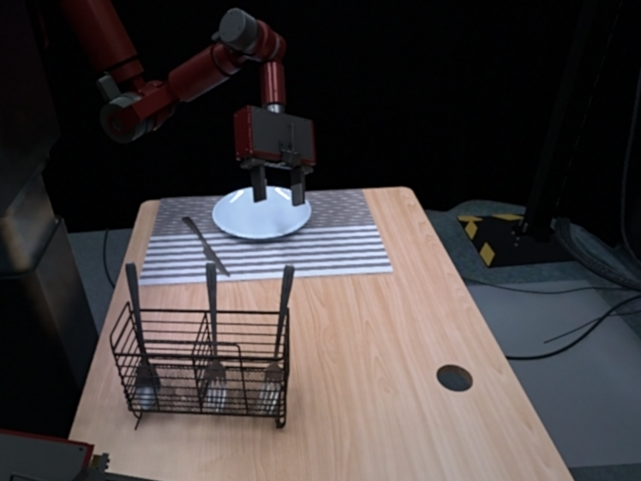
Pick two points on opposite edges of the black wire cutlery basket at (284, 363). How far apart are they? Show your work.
True size: about 20.5 cm
Edge pixels: (115, 365), (290, 363)
Apparent size = sqrt((290 - 115)^2 + (365 - 363)^2) = 175 px
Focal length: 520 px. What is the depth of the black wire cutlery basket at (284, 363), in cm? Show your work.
Depth = focal length * true size / apparent size = 520 * 20.5 / 175 = 60.9 cm
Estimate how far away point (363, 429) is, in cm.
66.0
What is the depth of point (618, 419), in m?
1.411
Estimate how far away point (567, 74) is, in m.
1.801
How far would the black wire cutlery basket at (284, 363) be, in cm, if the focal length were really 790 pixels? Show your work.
Depth = focal length * true size / apparent size = 790 * 20.5 / 175 = 92.5 cm
